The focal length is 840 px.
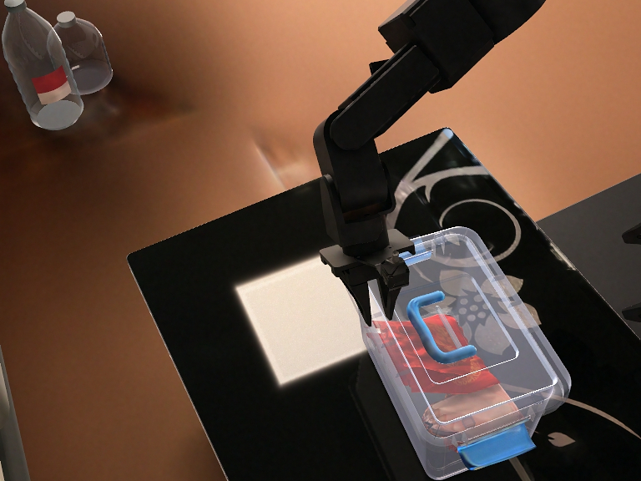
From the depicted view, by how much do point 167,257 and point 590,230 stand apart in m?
0.78

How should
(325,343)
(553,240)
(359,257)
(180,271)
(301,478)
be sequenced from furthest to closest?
(553,240)
(180,271)
(325,343)
(301,478)
(359,257)

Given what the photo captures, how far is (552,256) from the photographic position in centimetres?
128.7

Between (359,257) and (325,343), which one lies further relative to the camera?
(325,343)

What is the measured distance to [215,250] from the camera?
1.32 m

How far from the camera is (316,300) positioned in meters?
1.26

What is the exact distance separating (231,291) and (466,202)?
40.8 cm

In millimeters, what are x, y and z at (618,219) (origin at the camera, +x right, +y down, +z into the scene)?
(559, -40, 1572)

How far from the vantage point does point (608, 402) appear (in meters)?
1.13

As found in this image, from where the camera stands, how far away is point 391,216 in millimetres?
1352

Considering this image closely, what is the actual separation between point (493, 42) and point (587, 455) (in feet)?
1.77

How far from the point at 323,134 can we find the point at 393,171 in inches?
19.26

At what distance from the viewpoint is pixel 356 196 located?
94.8cm

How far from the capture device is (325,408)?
1.14 meters

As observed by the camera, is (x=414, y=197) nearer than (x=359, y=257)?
No

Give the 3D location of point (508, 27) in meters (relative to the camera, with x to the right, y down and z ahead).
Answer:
(0.222, -0.250, 0.985)

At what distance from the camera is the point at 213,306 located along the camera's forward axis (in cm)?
125.8

